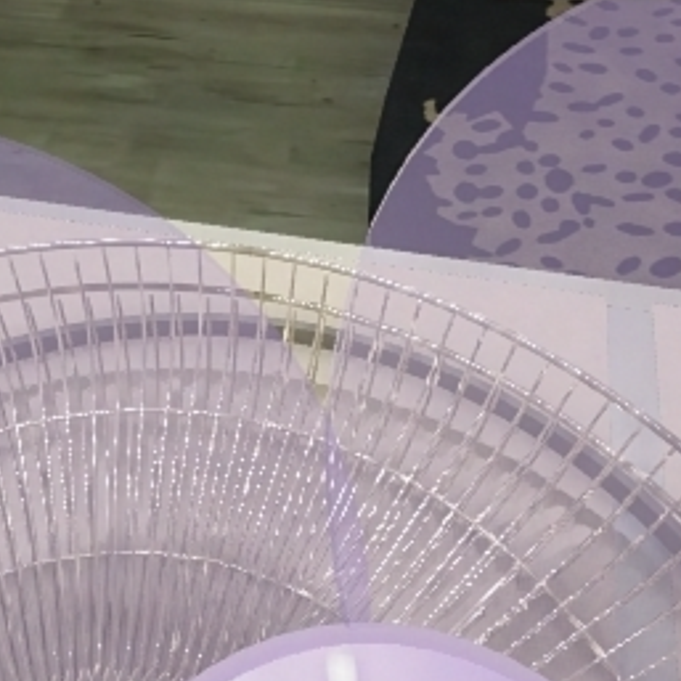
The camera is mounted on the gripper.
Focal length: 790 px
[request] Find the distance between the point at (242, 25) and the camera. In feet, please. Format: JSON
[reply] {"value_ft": 4.9}
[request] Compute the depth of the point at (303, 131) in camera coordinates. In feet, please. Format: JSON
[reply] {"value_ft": 4.3}
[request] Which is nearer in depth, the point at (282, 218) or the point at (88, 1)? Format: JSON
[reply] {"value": "point at (282, 218)"}
